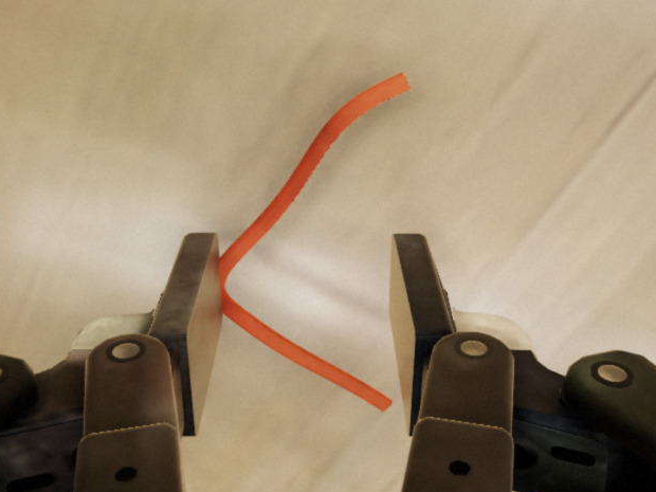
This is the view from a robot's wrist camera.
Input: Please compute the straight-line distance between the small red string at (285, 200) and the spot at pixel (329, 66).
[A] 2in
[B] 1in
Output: B
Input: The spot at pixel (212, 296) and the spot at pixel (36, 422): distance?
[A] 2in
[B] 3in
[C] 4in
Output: A
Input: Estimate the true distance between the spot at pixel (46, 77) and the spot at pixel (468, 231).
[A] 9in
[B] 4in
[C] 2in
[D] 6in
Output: B
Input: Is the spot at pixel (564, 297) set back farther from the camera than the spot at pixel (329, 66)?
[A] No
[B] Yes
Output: B
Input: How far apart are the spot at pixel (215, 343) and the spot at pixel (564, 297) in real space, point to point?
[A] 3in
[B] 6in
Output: A
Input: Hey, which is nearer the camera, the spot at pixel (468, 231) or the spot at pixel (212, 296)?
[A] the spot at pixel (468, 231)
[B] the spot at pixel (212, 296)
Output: B
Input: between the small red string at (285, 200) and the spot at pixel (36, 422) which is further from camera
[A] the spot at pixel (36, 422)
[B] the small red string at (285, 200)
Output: B
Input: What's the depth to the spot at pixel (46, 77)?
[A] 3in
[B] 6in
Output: B
